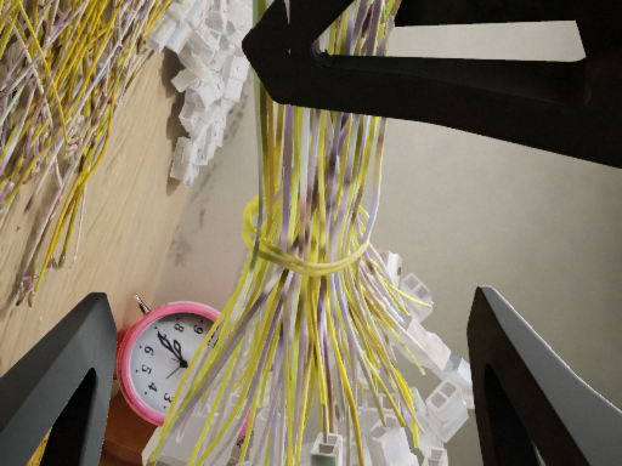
the white connector housing at (190, 121) z distance from camera: 419 millimeters
the point at (526, 435) camera distance: 123 millimeters
the point at (558, 107) depth estimate: 103 millimeters
d(the point at (526, 435), the white connector housing at (190, 121)): 334 millimeters
the point at (9, 271) camera range: 299 millimeters
more remote of the point at (142, 178) and the point at (281, 348): the point at (142, 178)
